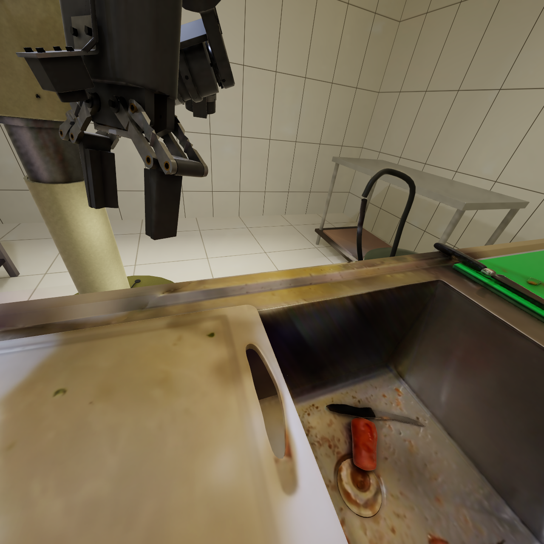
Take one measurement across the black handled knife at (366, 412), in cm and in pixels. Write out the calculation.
Physical size ≈ 20.9 cm
Opposite edges: (326, 406), (413, 419)
Apparent size = √((413 - 326)² + (419 - 406)²) = 88 px
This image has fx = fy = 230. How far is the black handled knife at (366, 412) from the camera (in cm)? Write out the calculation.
Distance = focal length × physical size / apparent size = 230 × 20.9 / 88 = 54.6 cm
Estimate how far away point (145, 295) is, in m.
0.353
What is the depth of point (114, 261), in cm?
79.5
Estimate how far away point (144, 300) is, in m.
0.348
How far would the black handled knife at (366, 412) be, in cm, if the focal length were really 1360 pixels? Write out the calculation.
Distance = focal length × physical size / apparent size = 1360 × 20.9 / 88 = 323.0 cm
